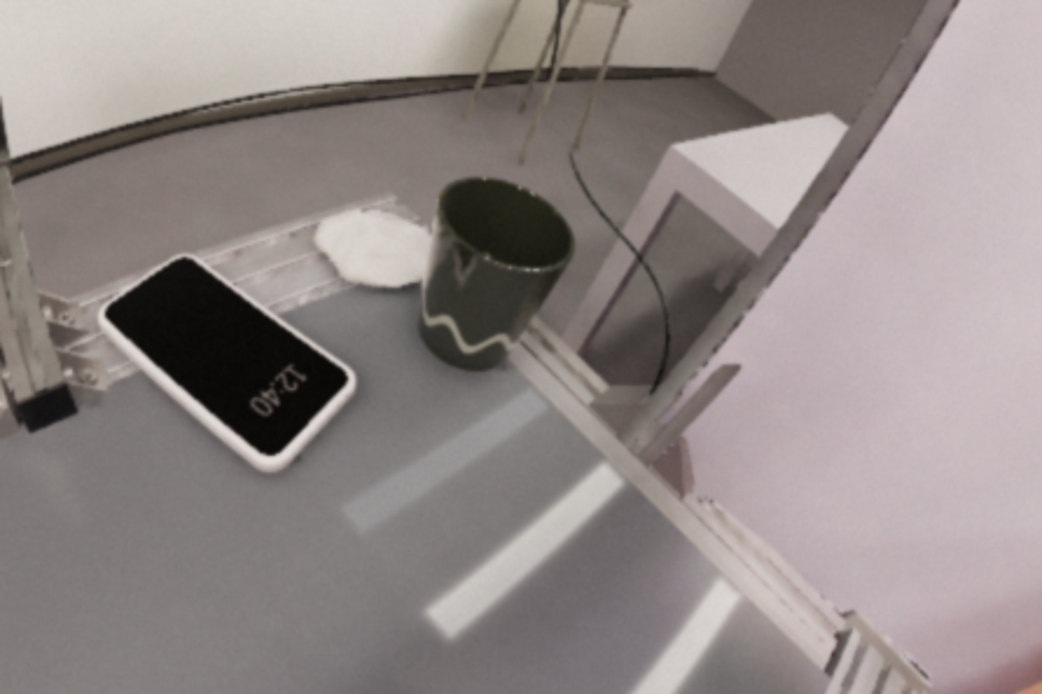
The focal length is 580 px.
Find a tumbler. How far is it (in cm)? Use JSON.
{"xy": [470, 297], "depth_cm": 31.2}
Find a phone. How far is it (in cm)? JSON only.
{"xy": [188, 349], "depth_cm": 29.6}
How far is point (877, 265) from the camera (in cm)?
21.6
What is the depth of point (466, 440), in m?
0.330
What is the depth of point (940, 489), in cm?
24.1
